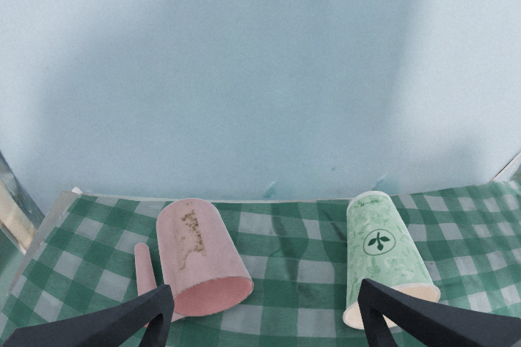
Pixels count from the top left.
How far is it, along the gripper's heading, from the fingertips to the spot at <207, 297>? Report lengths in mm. Digits only. 100
The pink cup at <215, 270> on the left side of the tool? Yes.
Please estimate the fingertips' distance from the spot at <380, 265>. Report lengths in mm. Digits only. 122
Depth reading at the spot at <217, 239>? Report lengths in mm. Digits only. 199
To line the hand up with the spot at <207, 297>, how far left or right, and how far up or down? Report lengths in mm. 57 to the left, 95 down
Could you tell me how far to the left or right the spot at <217, 239> is from the fingers? Report lengths in mm. 40 to the left
Given the gripper's current pointing direction, how far ahead of the fingertips is the pink cup at <215, 270>? Report lengths in mm. Digits only. 65
